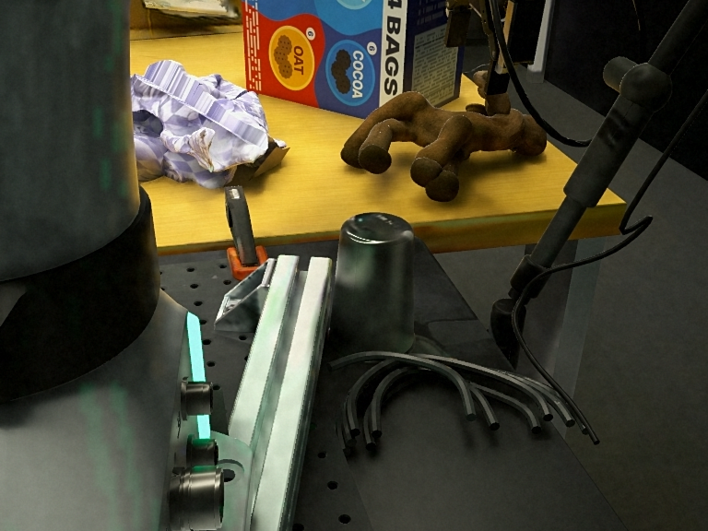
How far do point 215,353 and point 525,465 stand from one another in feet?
0.708

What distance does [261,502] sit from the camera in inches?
15.64

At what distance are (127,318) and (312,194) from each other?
0.547 meters

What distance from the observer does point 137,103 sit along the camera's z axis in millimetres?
824

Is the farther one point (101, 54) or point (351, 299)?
point (351, 299)

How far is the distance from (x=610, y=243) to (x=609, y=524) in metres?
1.990

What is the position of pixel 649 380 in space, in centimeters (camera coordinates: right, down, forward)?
(63.9, 24.8, 180.4)

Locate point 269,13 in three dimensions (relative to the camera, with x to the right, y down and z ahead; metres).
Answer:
(-0.105, -0.313, 1.037)

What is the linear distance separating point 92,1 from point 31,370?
0.116 m

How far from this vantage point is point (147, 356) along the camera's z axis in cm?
30.6

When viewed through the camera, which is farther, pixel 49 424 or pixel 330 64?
pixel 330 64

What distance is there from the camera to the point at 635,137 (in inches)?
22.19

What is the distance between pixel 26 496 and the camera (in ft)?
0.845

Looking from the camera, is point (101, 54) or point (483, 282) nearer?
point (101, 54)

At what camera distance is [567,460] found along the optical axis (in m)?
0.505

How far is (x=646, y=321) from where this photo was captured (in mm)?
2009

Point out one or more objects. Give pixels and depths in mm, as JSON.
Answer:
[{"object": "brown plush toy", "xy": [512, 129], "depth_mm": 878}, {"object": "steel cup", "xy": [380, 283], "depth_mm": 554}]

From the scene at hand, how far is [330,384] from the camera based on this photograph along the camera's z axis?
22.08 inches
